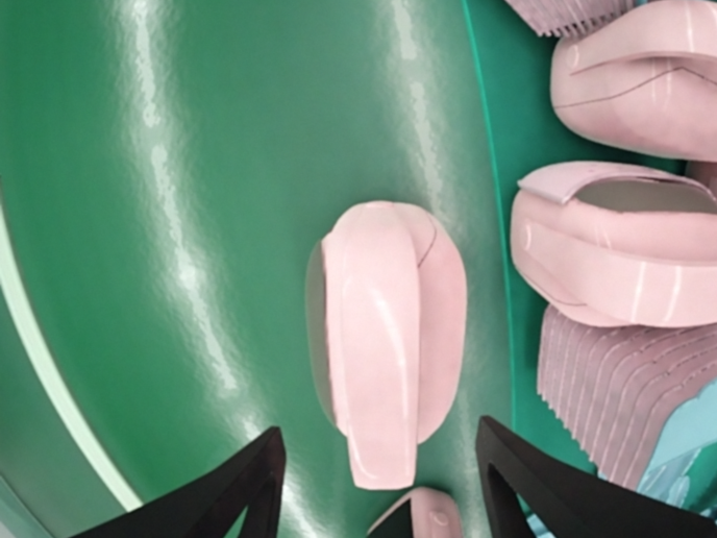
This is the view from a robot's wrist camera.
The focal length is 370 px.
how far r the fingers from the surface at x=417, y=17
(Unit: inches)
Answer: 8.1 inches.
